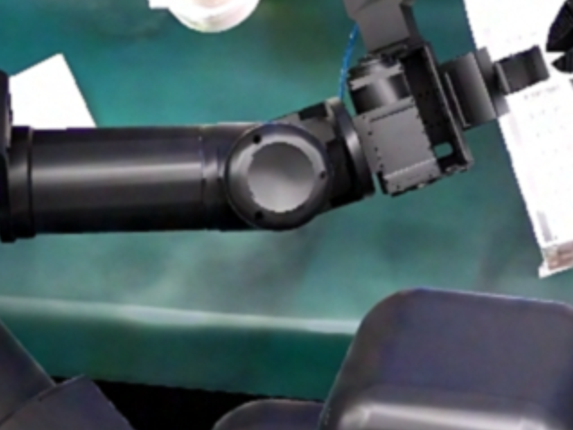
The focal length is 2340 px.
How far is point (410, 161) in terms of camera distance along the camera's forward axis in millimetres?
1642

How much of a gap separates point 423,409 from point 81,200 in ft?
1.560

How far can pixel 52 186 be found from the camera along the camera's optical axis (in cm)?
161.6

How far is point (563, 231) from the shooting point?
5.997ft

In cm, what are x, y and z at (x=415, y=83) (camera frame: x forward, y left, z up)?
(172.2, -9.5, 9.7)

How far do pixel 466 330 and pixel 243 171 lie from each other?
0.377 meters

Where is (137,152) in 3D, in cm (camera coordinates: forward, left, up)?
(162.3, 10.3, 4.3)

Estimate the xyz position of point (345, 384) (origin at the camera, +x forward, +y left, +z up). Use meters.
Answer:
(1.236, -0.031, -0.089)

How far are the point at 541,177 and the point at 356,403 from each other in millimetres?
655

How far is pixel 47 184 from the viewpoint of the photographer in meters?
1.616

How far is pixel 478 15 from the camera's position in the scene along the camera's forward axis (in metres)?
1.898

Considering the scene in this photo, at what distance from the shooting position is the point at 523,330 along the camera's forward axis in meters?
1.257

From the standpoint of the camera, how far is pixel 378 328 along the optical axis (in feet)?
4.177

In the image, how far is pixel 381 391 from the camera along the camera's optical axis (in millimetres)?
1219

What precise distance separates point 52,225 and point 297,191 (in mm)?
173

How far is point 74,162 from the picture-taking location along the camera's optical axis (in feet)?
5.311
